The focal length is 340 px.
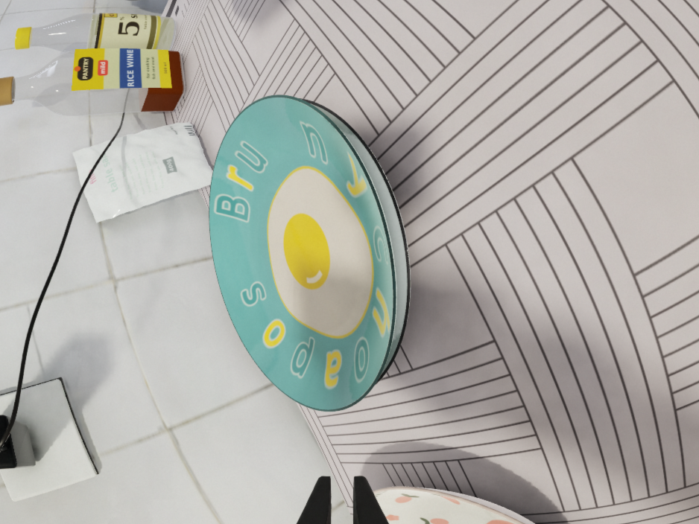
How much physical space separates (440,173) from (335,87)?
9.0 cm

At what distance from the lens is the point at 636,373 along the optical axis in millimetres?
106

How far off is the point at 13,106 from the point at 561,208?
0.571 meters

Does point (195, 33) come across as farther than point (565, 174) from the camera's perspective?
Yes

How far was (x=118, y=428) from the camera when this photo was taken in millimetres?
212

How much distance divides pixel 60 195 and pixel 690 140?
1.566 ft

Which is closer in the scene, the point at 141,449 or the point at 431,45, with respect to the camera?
the point at 431,45

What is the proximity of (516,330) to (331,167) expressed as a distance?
0.419 feet

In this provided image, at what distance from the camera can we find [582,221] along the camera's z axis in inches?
4.58

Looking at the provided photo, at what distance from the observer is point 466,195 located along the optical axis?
0.152 meters

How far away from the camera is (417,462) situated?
20.9cm

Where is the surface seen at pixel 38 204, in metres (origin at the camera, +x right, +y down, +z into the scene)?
(-0.324, -0.059, 0.241)

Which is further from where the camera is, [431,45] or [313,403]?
[313,403]

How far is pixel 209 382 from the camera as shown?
0.281 m

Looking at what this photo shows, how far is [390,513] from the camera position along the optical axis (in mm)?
215

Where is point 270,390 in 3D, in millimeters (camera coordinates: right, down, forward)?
(-77, 128, 312)

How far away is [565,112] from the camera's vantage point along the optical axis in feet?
0.362
